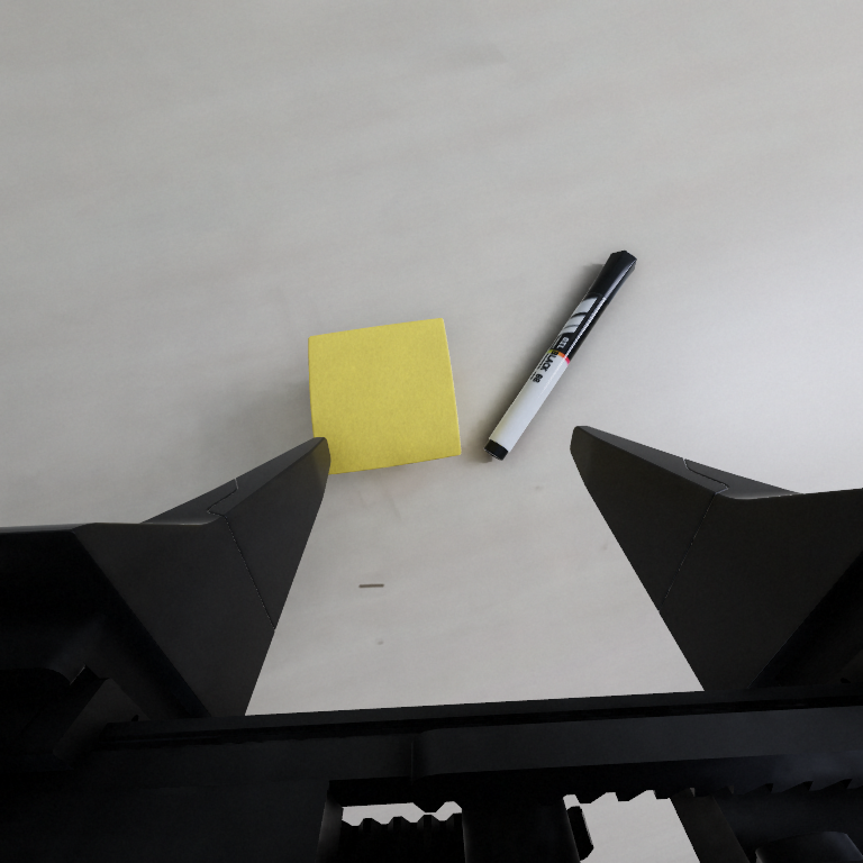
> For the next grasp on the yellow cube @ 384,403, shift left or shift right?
My answer: left.
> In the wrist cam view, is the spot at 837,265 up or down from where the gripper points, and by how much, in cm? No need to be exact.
Go 6 cm up.
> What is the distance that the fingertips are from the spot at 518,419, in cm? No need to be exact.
I'd put it at 8 cm.
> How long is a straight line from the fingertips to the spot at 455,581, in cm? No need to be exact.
The spot at 455,581 is 11 cm away.
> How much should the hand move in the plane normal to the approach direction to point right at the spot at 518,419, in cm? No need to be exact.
Move 4 cm right and 2 cm down.
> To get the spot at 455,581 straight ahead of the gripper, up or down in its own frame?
Move the gripper down.
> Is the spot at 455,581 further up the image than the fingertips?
No.
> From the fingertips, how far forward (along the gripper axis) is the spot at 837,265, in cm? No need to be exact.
About 12 cm.
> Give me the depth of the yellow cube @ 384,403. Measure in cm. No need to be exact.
It's roughly 13 cm from the lens.
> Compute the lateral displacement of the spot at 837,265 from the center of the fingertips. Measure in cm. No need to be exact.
Roughly 26 cm right for the spot at 837,265.
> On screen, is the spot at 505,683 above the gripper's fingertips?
No.
